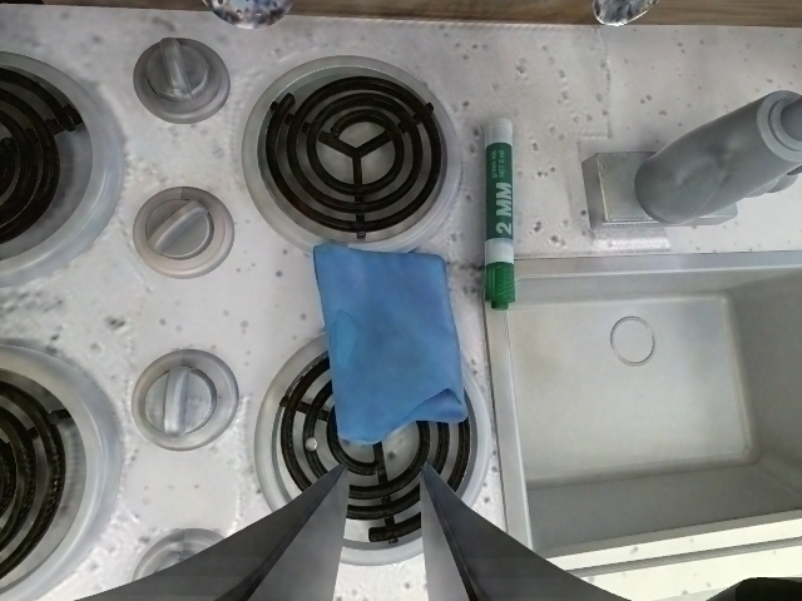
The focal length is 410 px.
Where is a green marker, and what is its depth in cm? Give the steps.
Pixel: (500, 232)
Opposite edges: (499, 117), (499, 262)
Span in the image = 262 - 117 = 145 px
Actual span ≈ 9.3 cm
Depth = focal length * actual span / span in the image = 410 * 9.3 / 145 = 26.3 cm
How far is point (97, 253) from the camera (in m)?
0.229
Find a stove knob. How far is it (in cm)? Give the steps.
Pixel: (182, 239)
Opposite edges: (179, 199), (179, 260)
Span in the image = 260 - 199 = 61 px
Actual span ≈ 3.5 cm
Depth = focal length * actual span / span in the image = 410 * 3.5 / 61 = 23.5 cm
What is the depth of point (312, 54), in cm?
26.1
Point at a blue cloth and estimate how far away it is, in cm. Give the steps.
Pixel: (389, 296)
Opposite edges: (379, 251), (403, 424)
Span in the image = sqrt((403 - 379)^2 + (424 - 251)^2) = 175 px
Actual span ≈ 9.6 cm
Depth = focal length * actual span / span in the image = 410 * 9.6 / 175 = 22.5 cm
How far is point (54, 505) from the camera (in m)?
0.194
